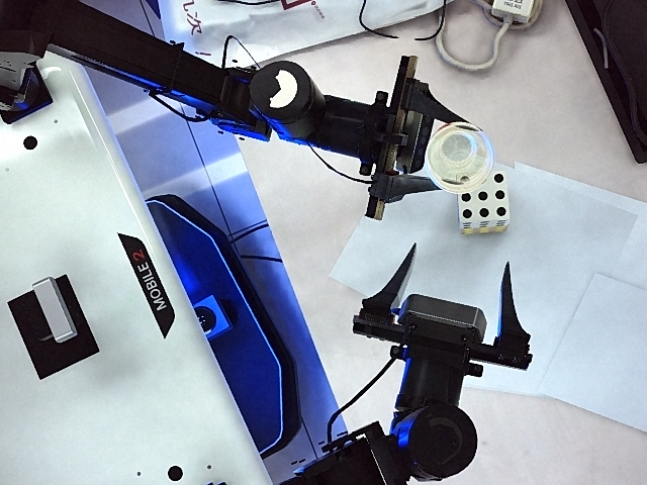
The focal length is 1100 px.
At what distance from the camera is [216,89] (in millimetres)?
1130

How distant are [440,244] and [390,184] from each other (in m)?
0.28

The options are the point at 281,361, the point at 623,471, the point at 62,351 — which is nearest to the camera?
the point at 623,471

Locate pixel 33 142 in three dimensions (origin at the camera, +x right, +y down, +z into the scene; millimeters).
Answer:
(-379, -130, 1439)

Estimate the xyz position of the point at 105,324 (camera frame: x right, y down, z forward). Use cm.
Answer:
(-27.7, 10.5, 140.0)

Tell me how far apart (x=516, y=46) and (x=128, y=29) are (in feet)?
1.75

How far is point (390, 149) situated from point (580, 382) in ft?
1.34

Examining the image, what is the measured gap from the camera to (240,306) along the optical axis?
2.01 m

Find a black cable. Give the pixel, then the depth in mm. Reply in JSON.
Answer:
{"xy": [618, 59], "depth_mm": 1306}

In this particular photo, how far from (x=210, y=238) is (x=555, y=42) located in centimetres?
85.3

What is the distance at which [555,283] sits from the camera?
1.34 meters

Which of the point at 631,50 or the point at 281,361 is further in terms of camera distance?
the point at 281,361

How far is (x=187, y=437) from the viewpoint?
1.37 metres

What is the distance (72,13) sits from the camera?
104.0 centimetres

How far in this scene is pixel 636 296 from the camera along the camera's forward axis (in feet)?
4.36

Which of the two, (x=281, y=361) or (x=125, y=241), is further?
(x=281, y=361)

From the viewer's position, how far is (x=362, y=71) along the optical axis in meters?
1.40

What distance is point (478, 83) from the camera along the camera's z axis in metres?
1.38
